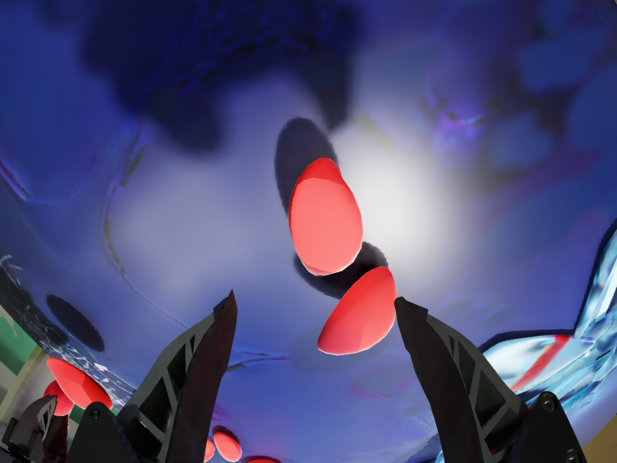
<question>Could you check which is nearer to the camera, the surface at x=146, y=309 or the long red ellipsoid @ x=224, y=444? Answer in a sentence.</question>
<answer>Of the two, the surface at x=146, y=309 and the long red ellipsoid @ x=224, y=444, the one nearest the camera is the surface at x=146, y=309.</answer>
<question>distance camera the surface at x=512, y=290
Answer in a sentence.</question>
<answer>The surface at x=512, y=290 lies at roughly 0.241 m from the camera.</answer>
<question>camera to the surface at x=469, y=299 distance pls
Answer in a sentence.</question>
<answer>From the viewpoint of this photo, the surface at x=469, y=299 is 0.244 m away.</answer>
